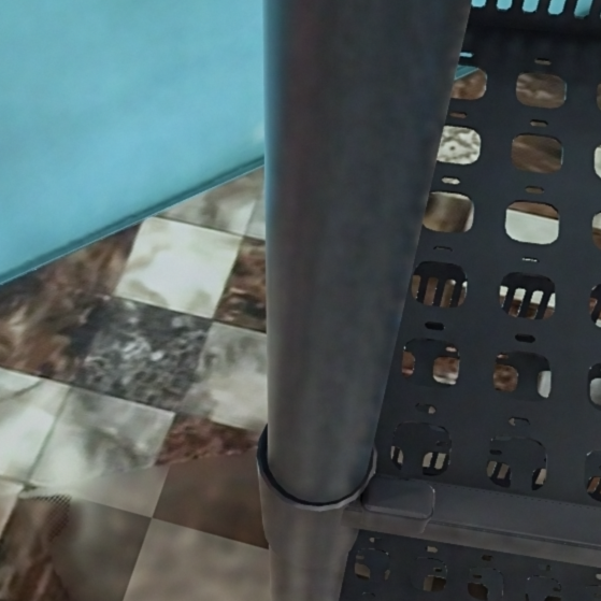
z offset the surface at (453, 440) from the black rod at (353, 127): 124 mm
the surface at (312, 362) camera range: 127 mm
est. distance the surface at (552, 192) to the surface at (317, 170): 164 mm
distance camera to the surface at (324, 152): 93 mm
the surface at (552, 192) camera distance: 248 mm
the surface at (433, 337) farther than the surface at (317, 170) by: 131 mm
the surface at (516, 331) to the black rod at (353, 127) dist: 147 mm
